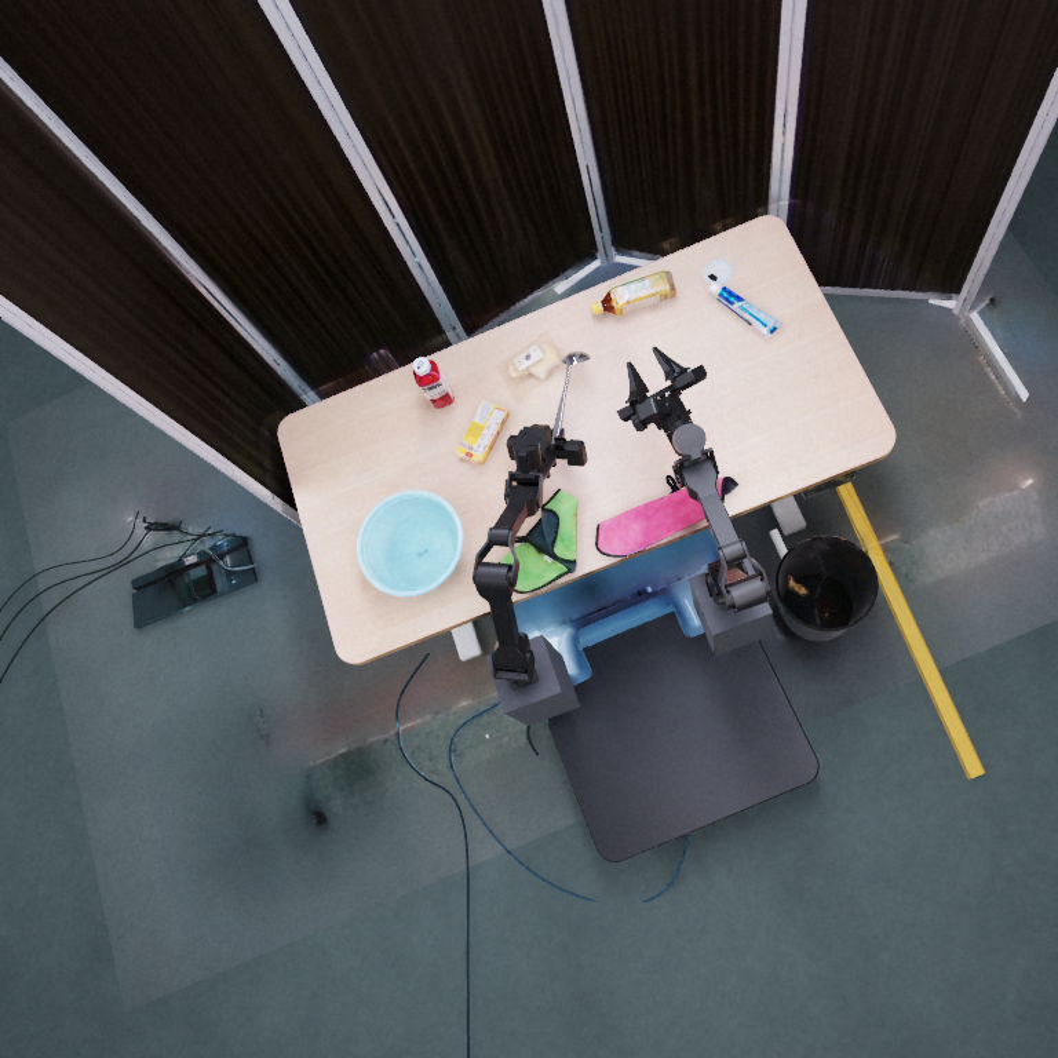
- What depth would a depth sensor at the camera report for the dark rectangular box at pixel (x=172, y=590), in meters?
- ~3.15 m
- Need depth of the black waste bin from the camera. (in meters)
- ~2.75 m
- Camera-to-yellow bottle at pixel (x=645, y=288) range, in meters?
- ~2.32 m
- Looking at the black waste bin, how wide is it, in meters?
- ~0.26 m
